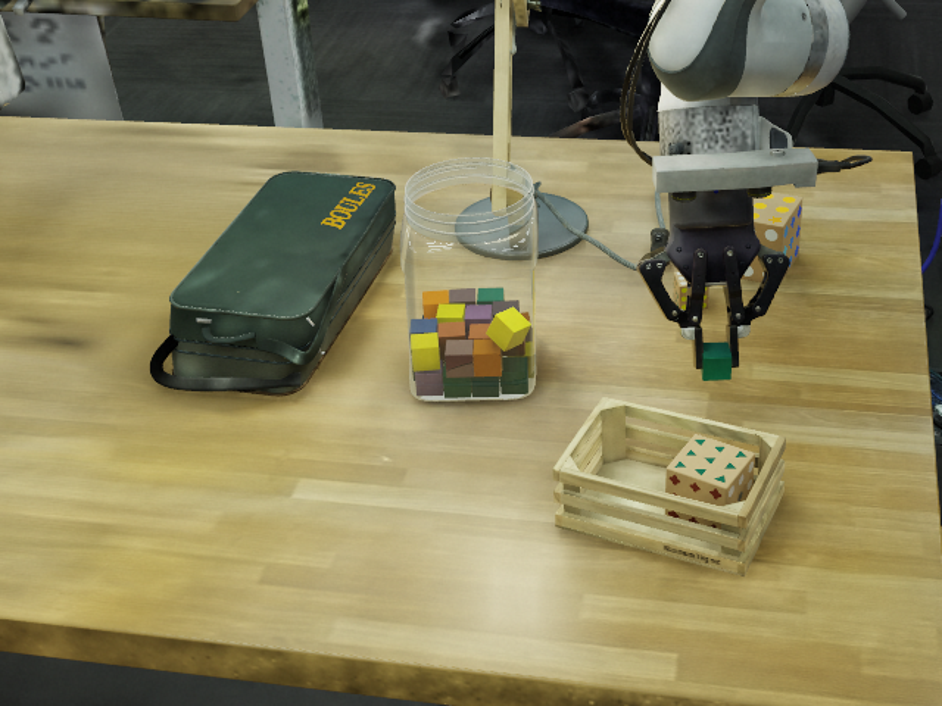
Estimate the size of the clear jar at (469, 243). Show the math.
Real span ~ 22.3 cm
Edge pixels: (469, 157), (469, 399)
Span in the image = 399 - 157 = 242 px
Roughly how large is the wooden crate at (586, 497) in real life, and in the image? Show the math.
Real span ~ 17.9 cm
Edge pixels: (561, 456), (775, 509)
Span in the image = sqrt((775 - 561)**2 + (509 - 456)**2) = 220 px
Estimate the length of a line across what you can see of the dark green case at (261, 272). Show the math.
Real span ~ 15.6 cm
Edge pixels: (214, 242), (344, 327)
Span in the image = sqrt((344 - 214)**2 + (327 - 242)**2) = 155 px
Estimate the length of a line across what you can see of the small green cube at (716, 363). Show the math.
Real span ~ 3.4 cm
Edge pixels: (716, 343), (716, 380)
Span in the image = 380 - 343 = 37 px
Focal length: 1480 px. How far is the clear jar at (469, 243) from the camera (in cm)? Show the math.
Distance from the camera = focal length * real span / span in the image = 1480 * 22.3 / 242 = 136.4 cm
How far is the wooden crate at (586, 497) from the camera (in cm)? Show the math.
Distance from the camera = focal length * real span / span in the image = 1480 * 17.9 / 220 = 120.4 cm
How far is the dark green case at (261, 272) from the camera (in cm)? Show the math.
Distance from the camera = focal length * real span / span in the image = 1480 * 15.6 / 155 = 149.0 cm
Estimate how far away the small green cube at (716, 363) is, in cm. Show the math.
Distance from the camera = focal length * real span / span in the image = 1480 * 3.4 / 37 = 136.0 cm
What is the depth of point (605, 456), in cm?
127.0
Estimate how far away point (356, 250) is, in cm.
147.0
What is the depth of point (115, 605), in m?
1.163
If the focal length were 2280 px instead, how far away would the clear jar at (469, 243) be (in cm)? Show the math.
Distance from the camera = focal length * real span / span in the image = 2280 * 22.3 / 242 = 210.1 cm
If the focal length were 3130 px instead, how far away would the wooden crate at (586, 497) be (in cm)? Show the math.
Distance from the camera = focal length * real span / span in the image = 3130 * 17.9 / 220 = 254.7 cm
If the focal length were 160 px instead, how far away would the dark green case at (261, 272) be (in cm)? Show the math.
Distance from the camera = focal length * real span / span in the image = 160 * 15.6 / 155 = 16.1 cm
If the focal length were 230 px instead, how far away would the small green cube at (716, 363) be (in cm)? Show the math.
Distance from the camera = focal length * real span / span in the image = 230 * 3.4 / 37 = 21.1 cm
